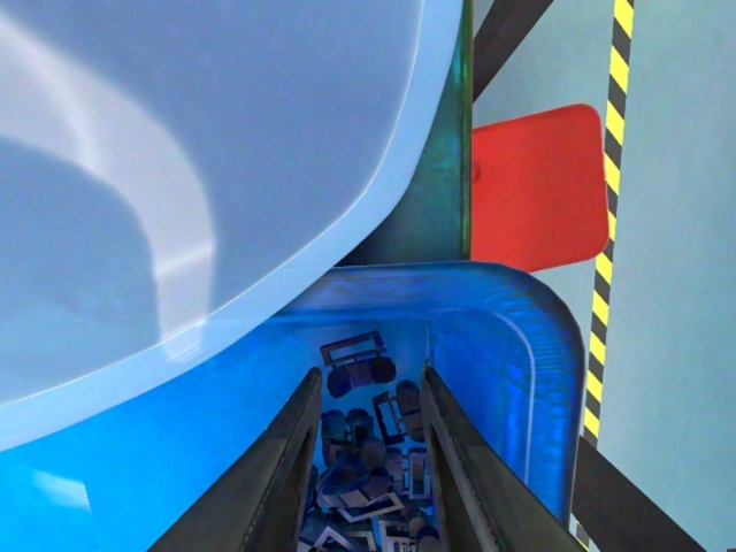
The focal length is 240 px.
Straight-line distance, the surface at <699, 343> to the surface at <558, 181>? Approx. 113.2 cm
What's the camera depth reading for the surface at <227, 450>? Approx. 11.5 cm
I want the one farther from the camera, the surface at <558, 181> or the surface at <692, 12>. The surface at <692, 12>
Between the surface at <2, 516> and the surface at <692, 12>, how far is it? Approx. 159.4 cm
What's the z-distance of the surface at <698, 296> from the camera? Approx. 85.0 cm
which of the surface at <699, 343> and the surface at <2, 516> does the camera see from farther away The surface at <699, 343>
